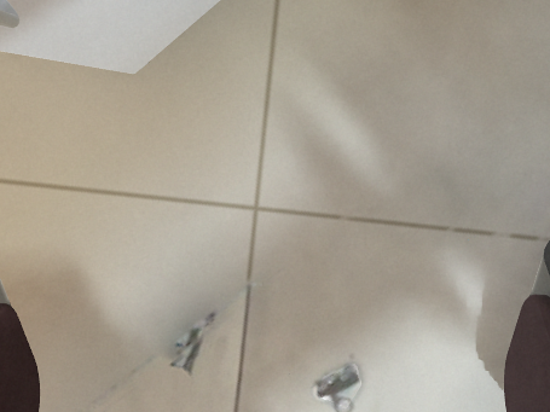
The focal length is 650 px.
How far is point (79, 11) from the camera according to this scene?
50.7 centimetres

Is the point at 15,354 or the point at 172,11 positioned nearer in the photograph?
the point at 15,354

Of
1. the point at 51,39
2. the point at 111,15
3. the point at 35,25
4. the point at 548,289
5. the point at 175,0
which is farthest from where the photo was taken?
the point at 175,0

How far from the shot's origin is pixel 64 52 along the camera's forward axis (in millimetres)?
571

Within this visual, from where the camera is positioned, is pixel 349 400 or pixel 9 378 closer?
pixel 9 378

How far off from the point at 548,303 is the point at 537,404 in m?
0.02

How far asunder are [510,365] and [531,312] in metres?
0.02

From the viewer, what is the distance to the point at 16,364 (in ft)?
0.39

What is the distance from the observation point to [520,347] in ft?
0.39

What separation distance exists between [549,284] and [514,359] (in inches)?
0.73

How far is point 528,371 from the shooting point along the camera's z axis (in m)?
0.11

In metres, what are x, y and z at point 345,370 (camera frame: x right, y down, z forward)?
(0.111, 0.261, 1.035)

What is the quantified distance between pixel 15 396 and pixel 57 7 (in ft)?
1.34

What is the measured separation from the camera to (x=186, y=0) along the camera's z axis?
726 millimetres

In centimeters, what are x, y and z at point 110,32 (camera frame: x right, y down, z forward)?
(-15.6, -16.5, 61.8)

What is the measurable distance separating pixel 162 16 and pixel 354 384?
2.104 ft

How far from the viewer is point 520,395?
11.8 cm

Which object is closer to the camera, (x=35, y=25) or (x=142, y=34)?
(x=35, y=25)

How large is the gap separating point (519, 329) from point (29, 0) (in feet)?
1.30

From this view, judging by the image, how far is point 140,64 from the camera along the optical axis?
2.781 feet

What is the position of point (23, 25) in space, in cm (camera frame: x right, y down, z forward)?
(-17.4, -12.5, 45.2)

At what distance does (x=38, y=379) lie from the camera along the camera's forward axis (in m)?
0.13

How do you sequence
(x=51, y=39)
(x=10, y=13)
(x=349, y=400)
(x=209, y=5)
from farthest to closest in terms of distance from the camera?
1. (x=349, y=400)
2. (x=209, y=5)
3. (x=51, y=39)
4. (x=10, y=13)
